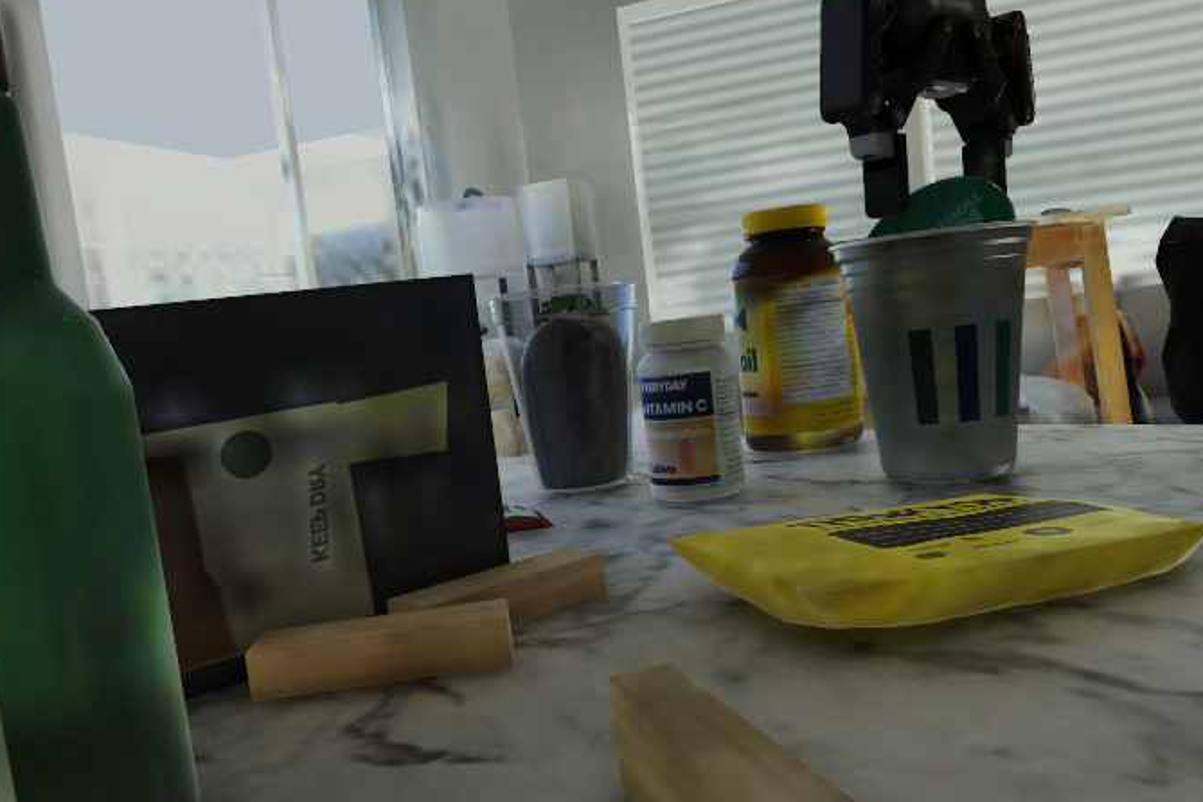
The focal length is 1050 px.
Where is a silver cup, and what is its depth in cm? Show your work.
Location: (912, 353)
Opposite edges: (932, 228), (963, 481)
Size in pixels = sqrt((963 - 932)^2 + (481 - 228)^2) = 255 px
True size ≈ 12.1 cm
Depth = focal length * true size / size in pixels = 1050 * 12.1 / 255 = 49.8 cm
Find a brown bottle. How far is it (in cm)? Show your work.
Location: (822, 391)
Opposite edges: (784, 228), (806, 452)
Size in pixels = sqrt((806 - 784)^2 + (452 - 228)^2) = 225 px
True size ≈ 14.3 cm
Depth = focal length * true size / size in pixels = 1050 * 14.3 / 225 = 66.7 cm
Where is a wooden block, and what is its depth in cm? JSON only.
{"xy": [698, 770], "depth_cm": 16.9}
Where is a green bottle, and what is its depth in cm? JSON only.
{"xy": [11, 752], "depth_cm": 19.2}
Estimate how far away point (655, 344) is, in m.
0.541
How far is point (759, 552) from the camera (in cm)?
32.6
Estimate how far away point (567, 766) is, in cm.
23.2
